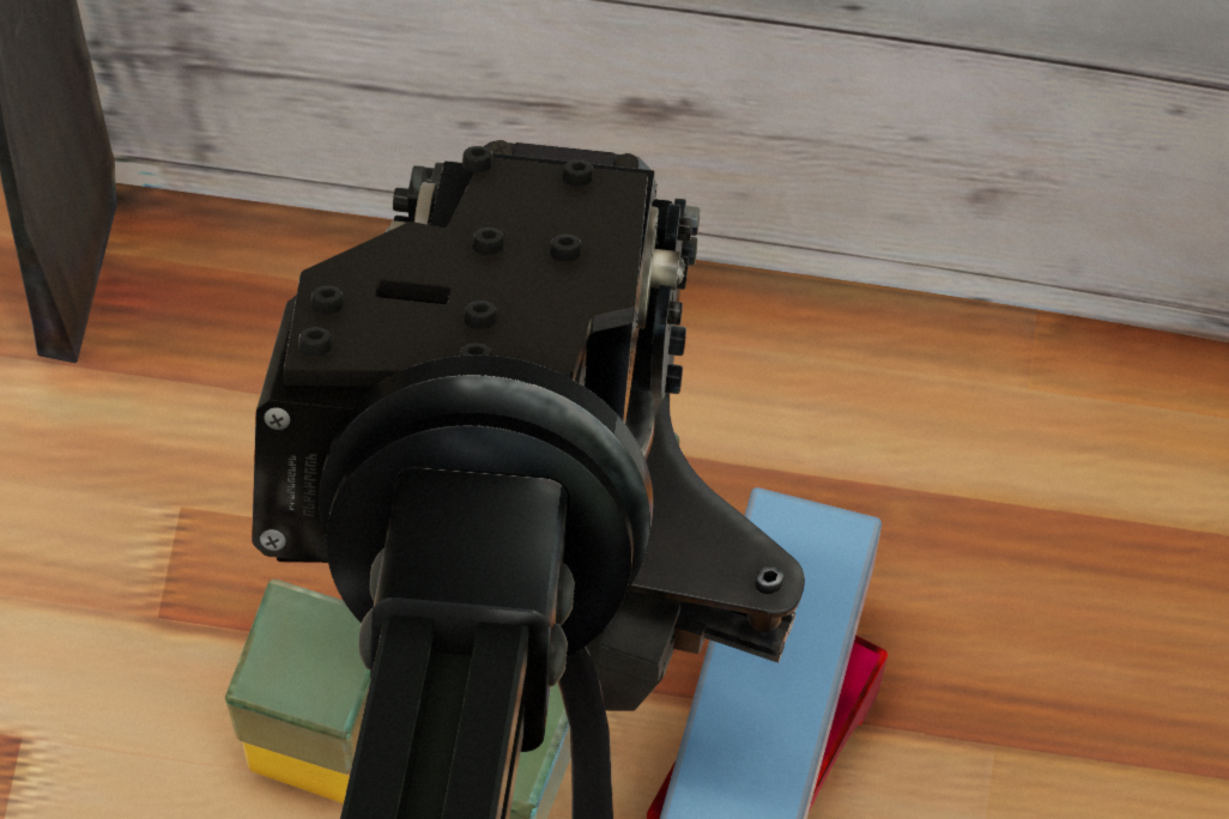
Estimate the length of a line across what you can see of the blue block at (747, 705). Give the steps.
Actual size ≈ 3.0 cm
Opposite edges: (694, 692), (831, 728)
Size in the image = √((831 - 694)² + (728 - 692)²) = 142 px
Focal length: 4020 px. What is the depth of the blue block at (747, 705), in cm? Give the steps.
Distance from the camera = focal length × actual size / size in the image = 4020 × 3.0 / 142 = 84.9 cm
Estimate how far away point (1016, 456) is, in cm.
93.3
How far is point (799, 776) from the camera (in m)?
0.845
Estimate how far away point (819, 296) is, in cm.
94.8
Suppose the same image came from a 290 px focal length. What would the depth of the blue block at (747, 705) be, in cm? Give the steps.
Distance from the camera = focal length × actual size / size in the image = 290 × 3.0 / 142 = 6.1 cm
